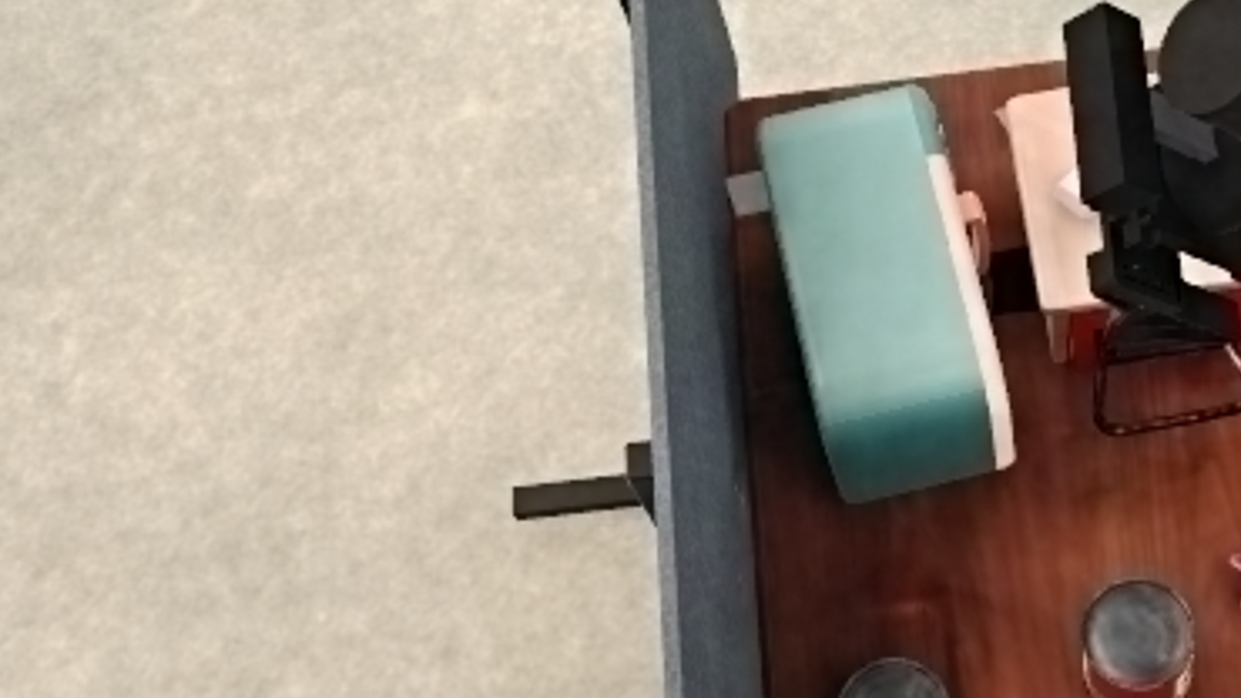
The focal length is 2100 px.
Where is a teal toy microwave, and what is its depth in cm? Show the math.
Pixel: (893, 370)
Opposite edges: (852, 97), (936, 482)
Span in the image = sqrt((936 - 852)^2 + (482 - 97)^2) = 394 px
Real span ≈ 23.2 cm
Distance = focal length * real span / span in the image = 2100 * 23.2 / 394 = 123.7 cm
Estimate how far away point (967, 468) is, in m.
1.24
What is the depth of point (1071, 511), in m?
1.28
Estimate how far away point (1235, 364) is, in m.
1.26
